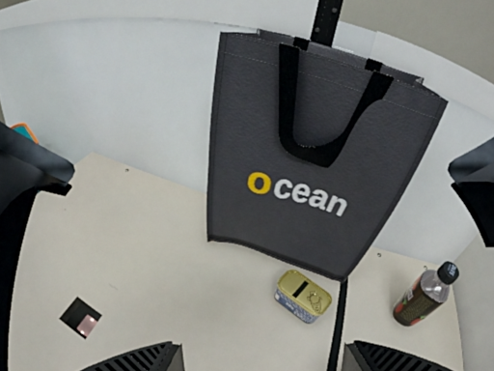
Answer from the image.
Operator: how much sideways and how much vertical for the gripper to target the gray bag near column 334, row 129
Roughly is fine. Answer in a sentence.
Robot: Correction is 9 centimeters right and 17 centimeters up.
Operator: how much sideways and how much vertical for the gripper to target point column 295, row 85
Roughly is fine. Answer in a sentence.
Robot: Correction is 4 centimeters right and 21 centimeters up.
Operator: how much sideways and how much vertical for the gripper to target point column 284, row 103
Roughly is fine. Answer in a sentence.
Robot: Correction is 3 centimeters right and 20 centimeters up.
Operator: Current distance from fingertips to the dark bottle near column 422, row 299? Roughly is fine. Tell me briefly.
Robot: Around 40 centimeters, I'd say.
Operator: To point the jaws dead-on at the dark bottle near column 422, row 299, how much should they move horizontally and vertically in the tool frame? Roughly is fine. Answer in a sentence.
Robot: Move 28 centimeters right and 10 centimeters down.
